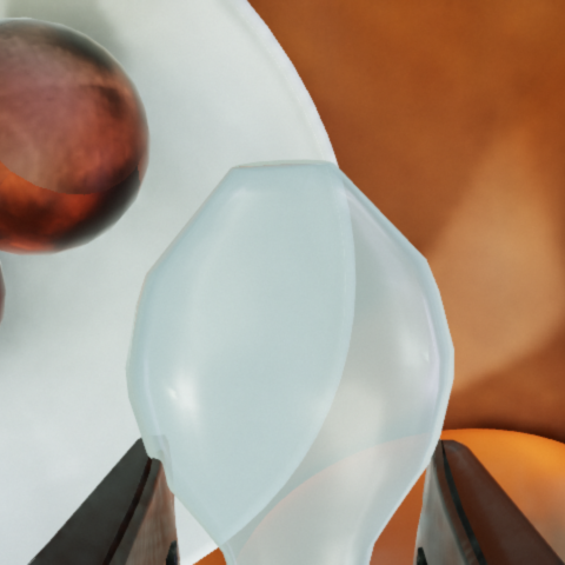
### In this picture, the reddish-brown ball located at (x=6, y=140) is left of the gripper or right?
left

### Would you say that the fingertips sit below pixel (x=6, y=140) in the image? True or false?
True

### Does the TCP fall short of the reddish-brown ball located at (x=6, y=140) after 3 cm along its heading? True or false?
True

